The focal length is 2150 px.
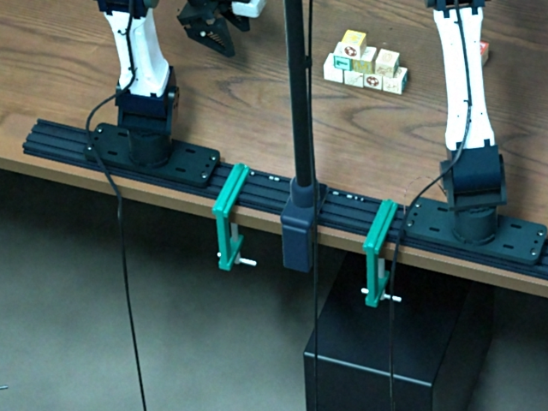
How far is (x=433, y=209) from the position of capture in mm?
3123

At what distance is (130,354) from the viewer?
155.74 inches

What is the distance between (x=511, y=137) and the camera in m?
3.262

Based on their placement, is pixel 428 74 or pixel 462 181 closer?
pixel 462 181

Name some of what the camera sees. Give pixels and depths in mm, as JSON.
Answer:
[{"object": "block", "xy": [401, 80], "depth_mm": 3311}]

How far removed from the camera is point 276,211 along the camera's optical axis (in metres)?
3.172

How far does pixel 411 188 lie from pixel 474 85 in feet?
0.880

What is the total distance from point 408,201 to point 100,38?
604 millimetres

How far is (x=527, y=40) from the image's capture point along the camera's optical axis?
3.401m

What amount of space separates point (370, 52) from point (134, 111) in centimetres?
39.9

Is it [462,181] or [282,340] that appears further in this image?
[282,340]

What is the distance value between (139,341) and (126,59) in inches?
40.67

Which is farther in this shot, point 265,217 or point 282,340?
point 282,340

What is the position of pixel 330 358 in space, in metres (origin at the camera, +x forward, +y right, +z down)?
(3.475, 0.092, 0.247)

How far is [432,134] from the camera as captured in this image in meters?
3.273

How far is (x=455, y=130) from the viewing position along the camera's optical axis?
2995 mm

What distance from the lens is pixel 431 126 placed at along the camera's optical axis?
129.32 inches

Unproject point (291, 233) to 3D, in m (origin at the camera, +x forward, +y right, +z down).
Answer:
(3.133, 0.026, 0.040)
